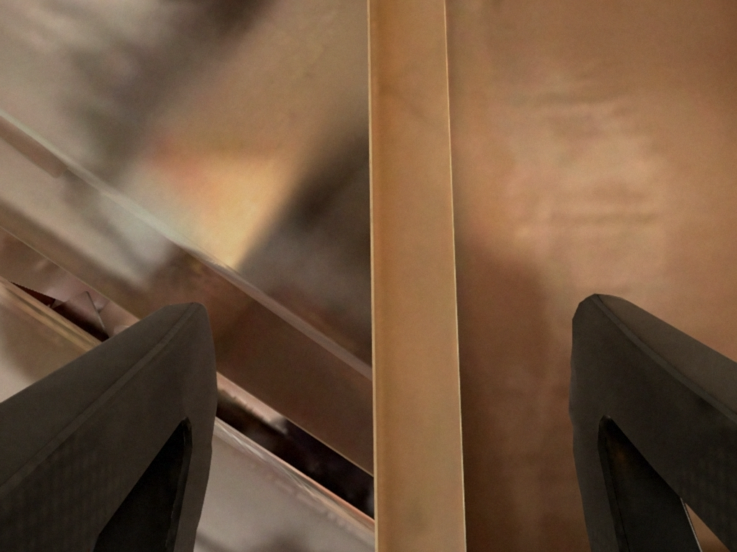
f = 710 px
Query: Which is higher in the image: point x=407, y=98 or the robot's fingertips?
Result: Point x=407, y=98
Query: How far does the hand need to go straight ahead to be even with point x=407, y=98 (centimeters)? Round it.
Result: 5 centimeters
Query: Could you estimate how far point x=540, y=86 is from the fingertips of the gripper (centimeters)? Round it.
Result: 10 centimeters
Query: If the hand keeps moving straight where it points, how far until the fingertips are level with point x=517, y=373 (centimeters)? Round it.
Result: 4 centimeters
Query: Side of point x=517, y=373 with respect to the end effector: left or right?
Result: Right
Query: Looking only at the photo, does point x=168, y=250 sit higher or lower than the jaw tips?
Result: Higher
